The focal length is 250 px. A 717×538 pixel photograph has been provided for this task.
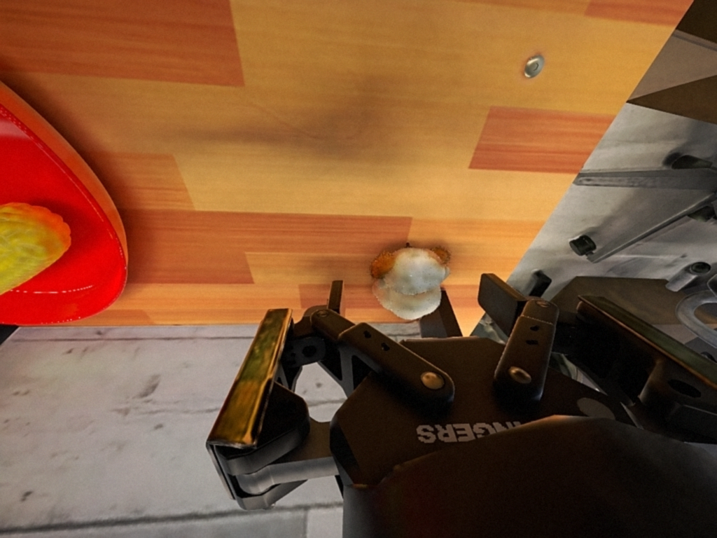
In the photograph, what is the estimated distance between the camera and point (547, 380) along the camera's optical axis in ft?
0.255

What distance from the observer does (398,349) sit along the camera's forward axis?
0.084 m

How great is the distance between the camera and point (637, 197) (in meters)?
0.843

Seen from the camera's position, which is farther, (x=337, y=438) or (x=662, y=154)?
(x=662, y=154)

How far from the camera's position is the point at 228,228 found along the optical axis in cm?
15.1

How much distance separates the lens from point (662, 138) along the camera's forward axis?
0.709 m

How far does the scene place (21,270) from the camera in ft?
0.404

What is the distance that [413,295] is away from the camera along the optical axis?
16.0 centimetres

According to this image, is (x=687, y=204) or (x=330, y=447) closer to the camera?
(x=330, y=447)

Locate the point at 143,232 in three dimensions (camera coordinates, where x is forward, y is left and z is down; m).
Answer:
(0.150, 0.128, -0.021)

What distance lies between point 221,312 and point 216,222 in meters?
0.088

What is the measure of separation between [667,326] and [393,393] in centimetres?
149.0

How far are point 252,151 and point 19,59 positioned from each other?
0.084m

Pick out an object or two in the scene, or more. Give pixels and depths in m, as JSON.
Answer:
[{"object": "white plush toy", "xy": [409, 270], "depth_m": 0.140}]

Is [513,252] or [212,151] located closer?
[212,151]

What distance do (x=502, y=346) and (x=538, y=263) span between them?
1.162 m

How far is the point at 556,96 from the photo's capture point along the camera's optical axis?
115mm

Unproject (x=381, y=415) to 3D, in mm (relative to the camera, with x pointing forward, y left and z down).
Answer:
(70, -6, 40)
